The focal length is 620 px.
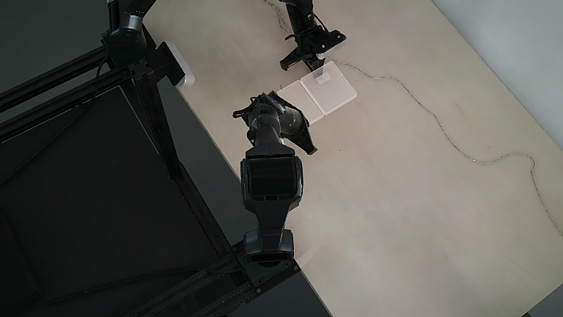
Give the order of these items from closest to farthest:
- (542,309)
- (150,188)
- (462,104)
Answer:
(150,188)
(462,104)
(542,309)

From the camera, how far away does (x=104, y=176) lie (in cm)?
144.1

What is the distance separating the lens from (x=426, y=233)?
4.672ft

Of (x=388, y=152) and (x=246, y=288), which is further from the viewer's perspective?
(x=388, y=152)

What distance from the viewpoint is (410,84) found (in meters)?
1.56

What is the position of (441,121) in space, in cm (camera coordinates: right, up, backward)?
(39.2, 9.1, -152.8)

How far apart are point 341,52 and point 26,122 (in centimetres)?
78.0

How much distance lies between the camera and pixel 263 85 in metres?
1.54

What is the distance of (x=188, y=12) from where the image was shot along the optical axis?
1.60m

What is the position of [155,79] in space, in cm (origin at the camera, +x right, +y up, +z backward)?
(-20.7, 13.0, -102.9)

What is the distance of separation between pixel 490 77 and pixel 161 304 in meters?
0.97

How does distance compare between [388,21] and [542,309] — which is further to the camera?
[542,309]

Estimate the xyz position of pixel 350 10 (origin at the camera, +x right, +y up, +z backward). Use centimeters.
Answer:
(18.1, 38.6, -163.0)

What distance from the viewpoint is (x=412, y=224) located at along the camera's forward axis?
1.43m

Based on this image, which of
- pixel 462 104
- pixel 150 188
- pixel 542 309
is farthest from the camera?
pixel 542 309

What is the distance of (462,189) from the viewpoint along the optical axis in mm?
1467

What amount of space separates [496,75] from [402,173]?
14.70 inches

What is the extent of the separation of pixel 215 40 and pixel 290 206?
708 millimetres

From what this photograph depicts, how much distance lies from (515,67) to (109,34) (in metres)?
0.96

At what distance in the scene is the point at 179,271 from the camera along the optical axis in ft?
4.47

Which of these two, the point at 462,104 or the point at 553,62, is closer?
the point at 553,62

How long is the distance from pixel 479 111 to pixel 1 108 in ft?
3.79

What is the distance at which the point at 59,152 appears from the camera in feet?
4.78
